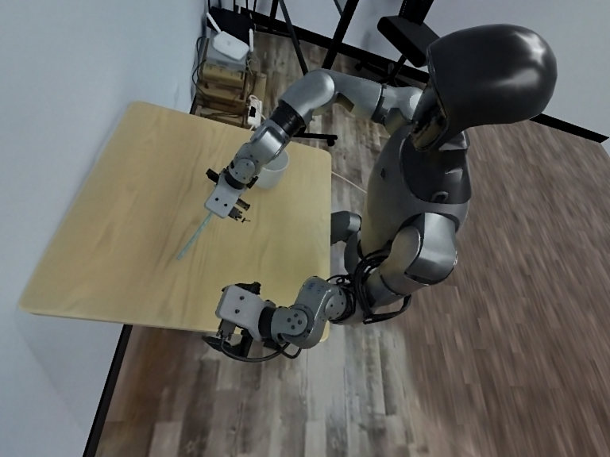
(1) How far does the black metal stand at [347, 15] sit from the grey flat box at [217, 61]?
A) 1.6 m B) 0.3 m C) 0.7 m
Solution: C
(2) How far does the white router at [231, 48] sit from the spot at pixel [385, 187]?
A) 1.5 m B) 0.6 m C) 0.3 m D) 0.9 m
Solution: A
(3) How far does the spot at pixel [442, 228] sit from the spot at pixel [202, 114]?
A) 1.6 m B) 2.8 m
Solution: A
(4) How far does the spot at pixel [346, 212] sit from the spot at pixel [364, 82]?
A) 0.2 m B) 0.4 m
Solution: B
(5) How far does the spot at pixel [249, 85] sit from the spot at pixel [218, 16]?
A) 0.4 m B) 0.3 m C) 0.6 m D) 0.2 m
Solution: A
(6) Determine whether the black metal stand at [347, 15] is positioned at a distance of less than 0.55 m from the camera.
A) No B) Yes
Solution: A
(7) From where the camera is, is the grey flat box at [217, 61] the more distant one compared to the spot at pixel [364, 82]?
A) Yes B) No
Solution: A
